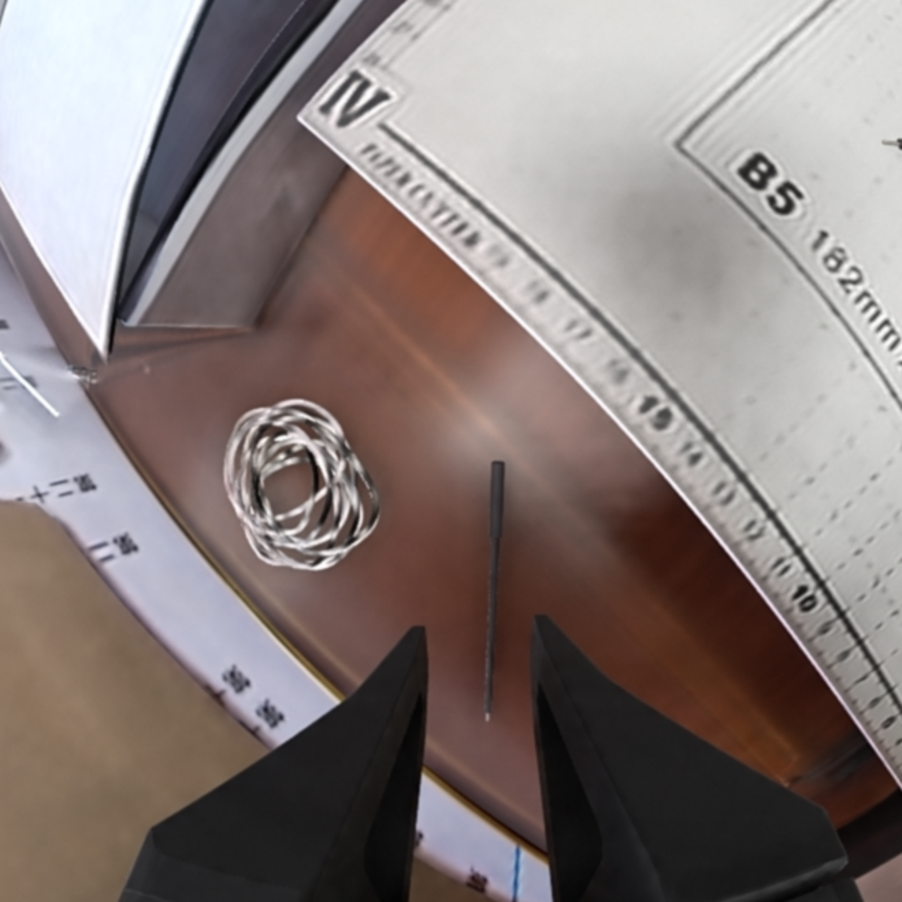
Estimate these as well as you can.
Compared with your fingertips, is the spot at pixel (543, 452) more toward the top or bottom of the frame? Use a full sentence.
The spot at pixel (543, 452) is closer to the top edge than the fingertips.
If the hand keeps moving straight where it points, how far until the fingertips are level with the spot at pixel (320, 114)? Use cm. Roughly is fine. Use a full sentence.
In the gripper's forward direction, the gap from the tips to the spot at pixel (320, 114) measures 3 centimeters.
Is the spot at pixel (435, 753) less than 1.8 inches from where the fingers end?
No.
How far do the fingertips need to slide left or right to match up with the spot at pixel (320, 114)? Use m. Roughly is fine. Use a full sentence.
To line the gripper up with the spot at pixel (320, 114), it needs to move 0.04 meters left.
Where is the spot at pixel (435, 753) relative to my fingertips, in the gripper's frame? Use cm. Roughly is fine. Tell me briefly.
You'd move 1 centimeter left, 9 centimeters down and 3 centimeters forward.
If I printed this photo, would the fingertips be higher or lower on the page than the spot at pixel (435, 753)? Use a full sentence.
The fingertips are higher in the photo.
